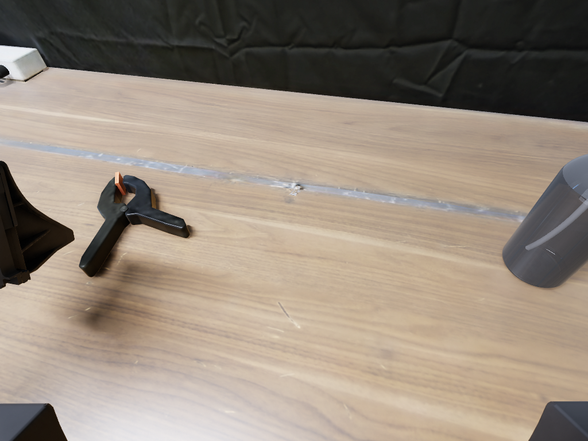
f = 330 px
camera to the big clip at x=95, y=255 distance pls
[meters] It's roughly 0.396 meters from the lens.
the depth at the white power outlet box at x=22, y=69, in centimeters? 73.1 centimeters from the camera.
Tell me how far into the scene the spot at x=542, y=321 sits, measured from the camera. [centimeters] It's roughly 34.4 centimeters from the lens.
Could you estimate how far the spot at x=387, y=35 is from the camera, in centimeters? I'd estimate 56.7 centimeters.
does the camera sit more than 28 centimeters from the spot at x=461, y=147 Yep.
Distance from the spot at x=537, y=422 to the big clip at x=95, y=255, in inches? Roughly 18.8 inches in a straight line.
